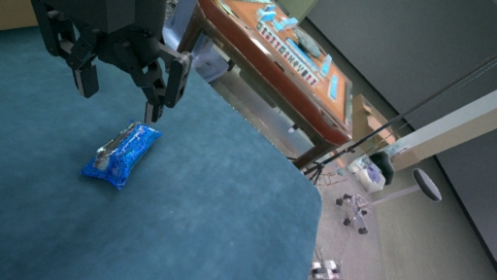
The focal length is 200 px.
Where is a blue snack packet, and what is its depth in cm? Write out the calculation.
Pixel: (115, 156)
Edges: (102, 177), (142, 123)
Span in the image = √((142 - 102)² + (177 - 123)²) = 67 px
Actual span ≈ 9.7 cm
Depth = focal length · actual span / span in the image = 200 · 9.7 / 67 = 29.0 cm
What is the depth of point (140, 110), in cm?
38.9
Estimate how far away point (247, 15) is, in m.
1.082
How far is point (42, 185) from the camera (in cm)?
25.2
